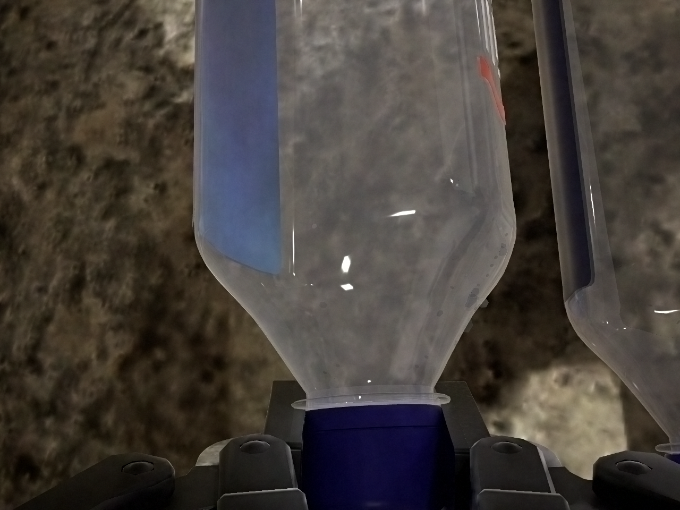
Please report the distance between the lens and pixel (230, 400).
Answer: 23.5 cm
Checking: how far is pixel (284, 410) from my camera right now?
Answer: 14.6 cm
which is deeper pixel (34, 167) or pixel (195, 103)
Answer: pixel (34, 167)
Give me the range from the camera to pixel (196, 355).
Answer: 24.2 cm
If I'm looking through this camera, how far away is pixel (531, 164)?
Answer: 22.8 cm
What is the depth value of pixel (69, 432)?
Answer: 24.8 cm
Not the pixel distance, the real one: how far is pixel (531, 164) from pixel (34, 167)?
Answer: 18.0 cm
